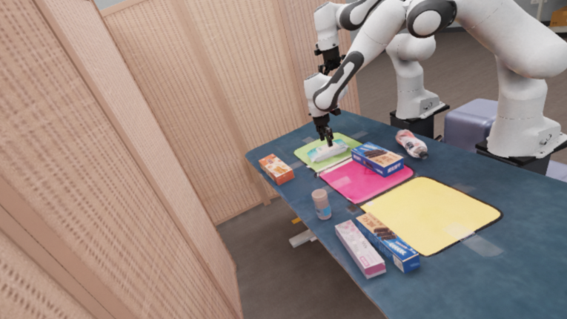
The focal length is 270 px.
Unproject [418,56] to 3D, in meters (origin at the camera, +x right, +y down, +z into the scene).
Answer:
(0.557, -0.436, 1.293)

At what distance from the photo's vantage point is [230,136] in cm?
200.1

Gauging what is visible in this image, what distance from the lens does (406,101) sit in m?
1.468

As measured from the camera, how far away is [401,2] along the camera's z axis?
944mm

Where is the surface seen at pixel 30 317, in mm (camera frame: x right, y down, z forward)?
(-373, 232, 337)

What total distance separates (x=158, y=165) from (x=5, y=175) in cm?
66.4

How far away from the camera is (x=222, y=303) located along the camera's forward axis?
1208 millimetres

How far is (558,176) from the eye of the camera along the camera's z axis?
1.440 m

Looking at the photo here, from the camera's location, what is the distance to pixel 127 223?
0.676m

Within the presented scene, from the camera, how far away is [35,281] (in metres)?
0.369

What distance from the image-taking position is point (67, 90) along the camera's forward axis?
2.003ft

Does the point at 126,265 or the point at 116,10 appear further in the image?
the point at 116,10

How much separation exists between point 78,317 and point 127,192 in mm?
368

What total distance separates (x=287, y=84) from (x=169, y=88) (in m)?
0.811

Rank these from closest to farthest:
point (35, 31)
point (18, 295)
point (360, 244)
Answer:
point (18, 295) → point (35, 31) → point (360, 244)

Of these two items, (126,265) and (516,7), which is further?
(516,7)

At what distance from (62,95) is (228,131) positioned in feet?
4.585
